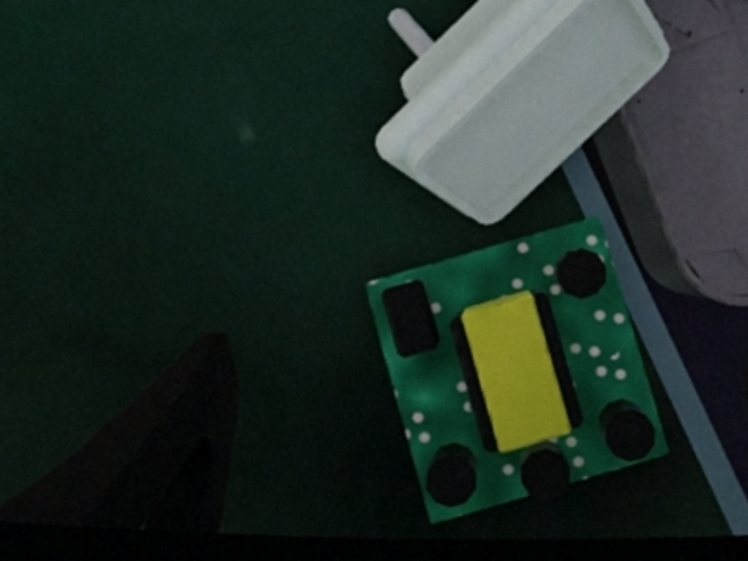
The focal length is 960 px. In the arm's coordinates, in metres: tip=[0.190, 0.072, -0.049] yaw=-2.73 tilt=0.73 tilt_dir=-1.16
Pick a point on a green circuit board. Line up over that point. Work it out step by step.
Green circuit board: pixel (556, 409)
Spot straight below the gripper: (493, 338)
Offset right in the picture ≈ 0.010 m
Offset up in the picture ≈ -0.012 m
Picture right, in the arm's axes = (cos(yaw), sin(yaw)) = (cos(-2.73), sin(-2.73)) = (-0.916, -0.400)
Picture up, in the arm's axes = (-sin(yaw), cos(yaw)) = (0.400, -0.916)
Move = offset right × picture right + offset up × picture up = 0.010 × (-0.916, -0.400) + (-0.012) × (0.400, -0.916) = (-0.014, 0.007) m
Goal = tip + move = (0.190, 0.072) + (-0.014, 0.007) = (0.176, 0.079) m
Length of the move = √((-0.014)² + 0.007²) = 0.016 m
Already lined up (within 0.02 m)? 0.016 < 0.02, so yes
